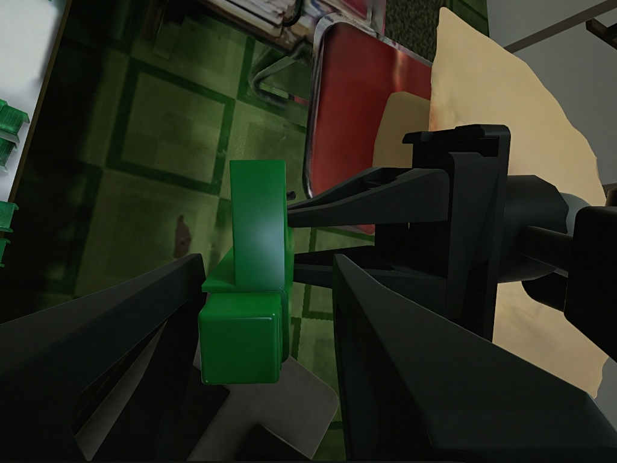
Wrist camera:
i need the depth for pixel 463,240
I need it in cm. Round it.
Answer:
approximately 16cm
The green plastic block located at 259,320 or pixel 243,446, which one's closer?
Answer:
the green plastic block located at 259,320
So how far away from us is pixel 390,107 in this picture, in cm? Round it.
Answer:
approximately 75cm
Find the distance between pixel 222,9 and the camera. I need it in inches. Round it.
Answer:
approximately 32in
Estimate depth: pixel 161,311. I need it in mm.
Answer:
approximately 82mm
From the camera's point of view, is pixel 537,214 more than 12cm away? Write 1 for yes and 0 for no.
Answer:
1
